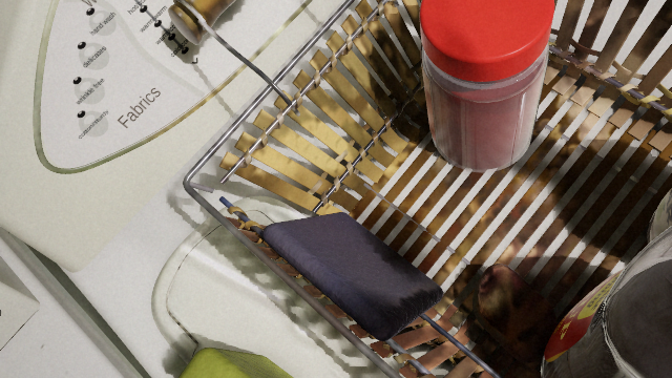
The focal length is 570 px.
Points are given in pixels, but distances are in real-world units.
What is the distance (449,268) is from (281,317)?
0.367 ft

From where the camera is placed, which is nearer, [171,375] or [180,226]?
[171,375]

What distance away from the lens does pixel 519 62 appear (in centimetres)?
27.4

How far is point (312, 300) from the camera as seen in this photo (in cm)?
27.8

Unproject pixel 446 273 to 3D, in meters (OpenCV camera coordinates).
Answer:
(0.069, 0.053, 0.360)

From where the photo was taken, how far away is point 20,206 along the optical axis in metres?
0.381

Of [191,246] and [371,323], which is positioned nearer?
[371,323]

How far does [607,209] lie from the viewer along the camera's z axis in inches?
14.03

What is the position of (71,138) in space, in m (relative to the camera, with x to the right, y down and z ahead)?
(-0.177, -0.034, 0.385)

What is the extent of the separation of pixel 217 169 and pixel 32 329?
177 mm

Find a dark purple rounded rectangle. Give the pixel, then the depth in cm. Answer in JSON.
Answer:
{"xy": [313, 249], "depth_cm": 30.1}

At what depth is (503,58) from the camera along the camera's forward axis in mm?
268

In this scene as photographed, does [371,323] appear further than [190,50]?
No

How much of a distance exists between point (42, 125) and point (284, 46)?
0.181 meters

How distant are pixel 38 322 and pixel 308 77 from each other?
272 mm

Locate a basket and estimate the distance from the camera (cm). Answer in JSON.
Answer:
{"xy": [187, 12], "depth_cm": 33.4}

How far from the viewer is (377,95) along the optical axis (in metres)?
0.375

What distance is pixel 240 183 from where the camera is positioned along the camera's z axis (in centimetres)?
41.9

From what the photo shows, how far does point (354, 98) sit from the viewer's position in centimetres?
36.4
